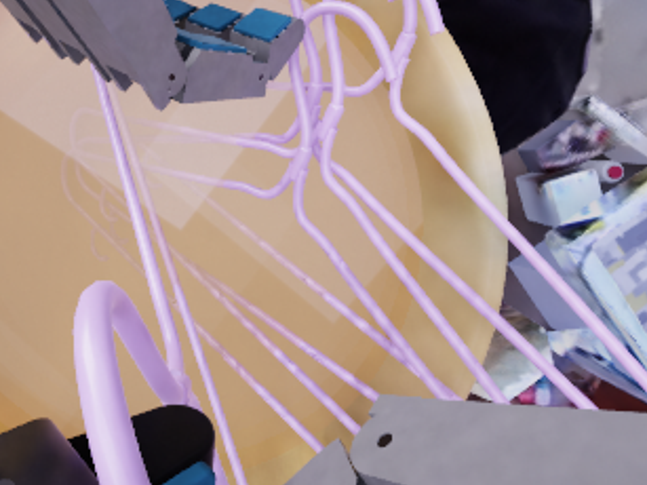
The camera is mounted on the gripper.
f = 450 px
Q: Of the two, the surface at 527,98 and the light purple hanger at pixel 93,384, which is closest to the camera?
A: The light purple hanger at pixel 93,384 is nearer the lens.
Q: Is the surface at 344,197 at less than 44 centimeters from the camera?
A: Yes
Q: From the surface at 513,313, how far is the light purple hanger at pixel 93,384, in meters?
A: 1.183 meters
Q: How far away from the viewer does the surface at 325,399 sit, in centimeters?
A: Roughly 28.6 centimeters from the viewpoint.
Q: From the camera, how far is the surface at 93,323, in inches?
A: Its depth is about 2.6 inches.
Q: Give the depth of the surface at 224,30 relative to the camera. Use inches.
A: About 8.1 inches.
